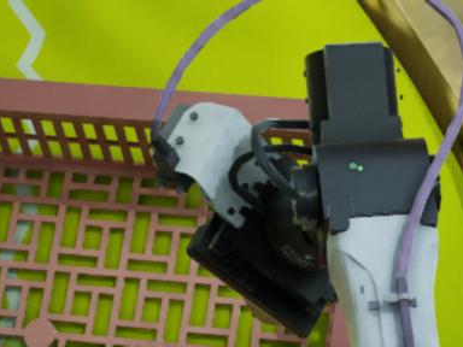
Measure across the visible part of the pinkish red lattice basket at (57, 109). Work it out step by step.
Real size ≈ 19.7 cm
Edge pixels: (93, 84), (93, 343)
Size in the image = 343 − 84 = 259 px
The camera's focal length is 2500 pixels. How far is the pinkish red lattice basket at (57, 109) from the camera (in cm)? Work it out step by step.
Depth = focal length × real size ÷ size in the image = 2500 × 19.7 ÷ 259 = 190.2 cm
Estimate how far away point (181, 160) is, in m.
1.605
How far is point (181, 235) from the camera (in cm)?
193.5
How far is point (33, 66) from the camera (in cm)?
212.5
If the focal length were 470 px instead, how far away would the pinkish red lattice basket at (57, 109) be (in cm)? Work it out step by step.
Depth = focal length × real size ÷ size in the image = 470 × 19.7 ÷ 259 = 35.7 cm
